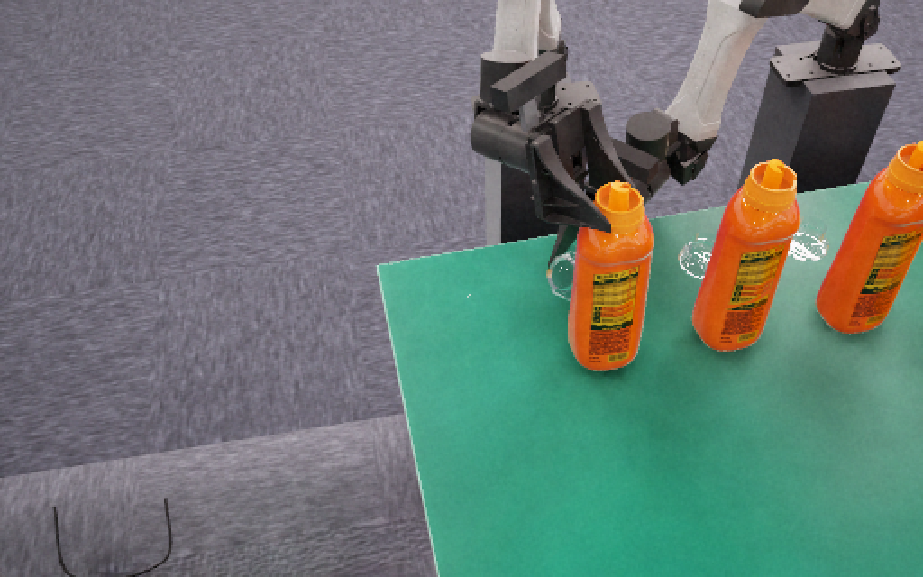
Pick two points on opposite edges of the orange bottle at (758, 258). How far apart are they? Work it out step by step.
True size ~ 8.9 cm
Edges: (714, 243), (783, 268)
Size in the image = sqrt((783 - 714)**2 + (268 - 243)**2) = 73 px
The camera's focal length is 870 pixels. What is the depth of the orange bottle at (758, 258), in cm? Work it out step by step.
Distance from the camera = focal length * true size / size in the image = 870 * 8.9 / 73 = 106.1 cm
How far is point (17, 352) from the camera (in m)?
2.100
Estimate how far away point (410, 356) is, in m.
1.124
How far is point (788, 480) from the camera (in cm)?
98.8
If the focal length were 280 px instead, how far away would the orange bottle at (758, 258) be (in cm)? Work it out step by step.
Distance from the camera = focal length * true size / size in the image = 280 * 8.9 / 73 = 34.1 cm
